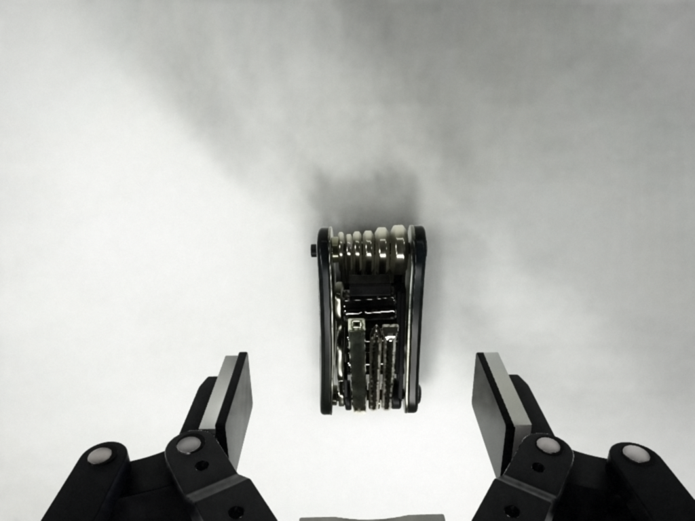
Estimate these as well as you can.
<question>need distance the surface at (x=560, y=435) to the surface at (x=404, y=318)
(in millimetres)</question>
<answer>about 116 millimeters</answer>
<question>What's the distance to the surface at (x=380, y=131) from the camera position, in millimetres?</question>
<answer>about 220 millimeters</answer>
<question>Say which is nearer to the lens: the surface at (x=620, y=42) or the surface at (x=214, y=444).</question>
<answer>the surface at (x=214, y=444)</answer>
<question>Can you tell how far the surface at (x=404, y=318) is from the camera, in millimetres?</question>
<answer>about 225 millimeters</answer>
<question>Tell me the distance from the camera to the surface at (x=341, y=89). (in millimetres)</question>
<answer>about 214 millimeters</answer>
